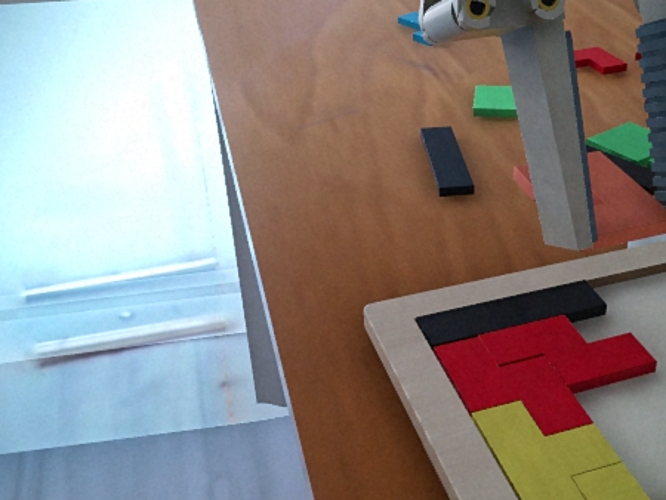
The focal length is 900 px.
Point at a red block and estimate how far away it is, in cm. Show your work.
Position in the image: (632, 363)
Edges: (485, 332), (643, 374)
Apparent size = √((643 - 485)² + (374 - 332)²) = 163 px
Physical size ≈ 4.8 cm
Depth = focal length × physical size / apparent size = 900 × 4.8 / 163 = 26.5 cm
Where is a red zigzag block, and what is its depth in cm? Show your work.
Position in the image: (545, 400)
Edges: (444, 370), (580, 403)
Apparent size = √((580 - 444)² + (403 - 370)²) = 140 px
Physical size ≈ 4.0 cm
Depth = focal length × physical size / apparent size = 900 × 4.0 / 140 = 25.7 cm
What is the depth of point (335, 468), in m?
0.245
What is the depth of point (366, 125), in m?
0.435
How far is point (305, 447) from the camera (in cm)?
25.2
